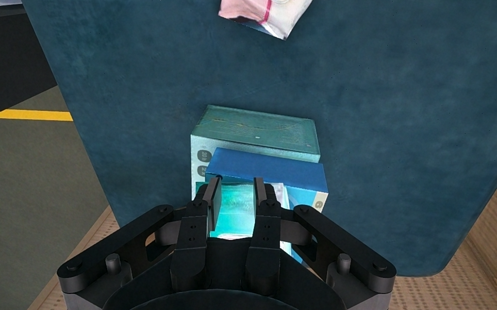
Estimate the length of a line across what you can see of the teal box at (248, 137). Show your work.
Physical span ≈ 18.2 cm
Edges: (191, 155), (311, 119)
Span in the image = √((311 − 191)² + (155 − 119)²) = 125 px
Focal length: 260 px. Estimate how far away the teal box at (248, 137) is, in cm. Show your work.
Depth = focal length × physical span ÷ span in the image = 260 × 18.2 ÷ 125 = 37.9 cm
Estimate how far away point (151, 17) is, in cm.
34.0
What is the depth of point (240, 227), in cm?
25.9
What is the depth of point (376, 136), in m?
0.397
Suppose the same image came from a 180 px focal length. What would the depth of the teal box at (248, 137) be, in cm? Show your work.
Depth = focal length × physical span ÷ span in the image = 180 × 18.2 ÷ 125 = 26.2 cm
